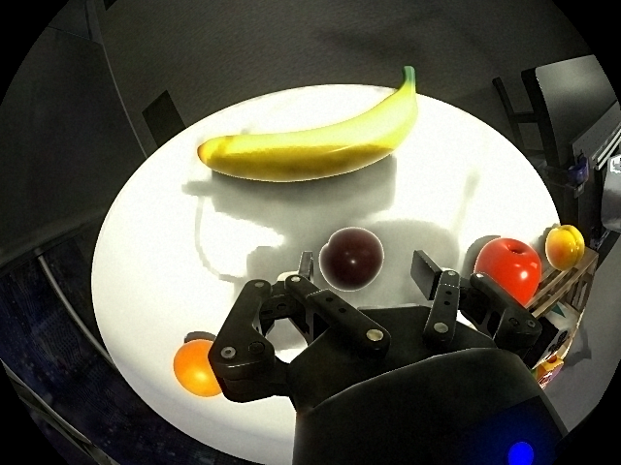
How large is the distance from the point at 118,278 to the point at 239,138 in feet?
0.805

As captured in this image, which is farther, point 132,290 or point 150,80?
point 150,80

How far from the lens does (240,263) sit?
0.687ft

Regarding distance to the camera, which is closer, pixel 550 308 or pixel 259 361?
pixel 259 361

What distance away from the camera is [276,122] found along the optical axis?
169 millimetres

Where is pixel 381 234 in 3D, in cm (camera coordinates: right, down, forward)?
(6.3, 0.2, 19.8)

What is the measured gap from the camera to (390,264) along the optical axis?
207 millimetres

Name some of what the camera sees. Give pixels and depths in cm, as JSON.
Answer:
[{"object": "dark red plum", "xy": [351, 271], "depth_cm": 15.3}, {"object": "yellow fruit", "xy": [561, 259], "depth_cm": 15.7}, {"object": "yellow banana", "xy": [338, 156], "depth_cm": 14.2}]

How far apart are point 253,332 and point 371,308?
5.1 centimetres

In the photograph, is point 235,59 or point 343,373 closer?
point 343,373

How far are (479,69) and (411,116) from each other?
162.3 centimetres

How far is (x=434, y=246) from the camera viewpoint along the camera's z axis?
0.658ft

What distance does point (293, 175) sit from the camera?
0.505 feet

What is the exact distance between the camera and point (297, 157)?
143 mm

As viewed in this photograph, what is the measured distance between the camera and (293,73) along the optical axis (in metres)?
1.032

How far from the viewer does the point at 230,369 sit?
0.063m

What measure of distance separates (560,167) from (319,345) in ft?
1.634

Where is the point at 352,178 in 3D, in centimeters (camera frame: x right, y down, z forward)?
(3.4, -4.4, 18.3)
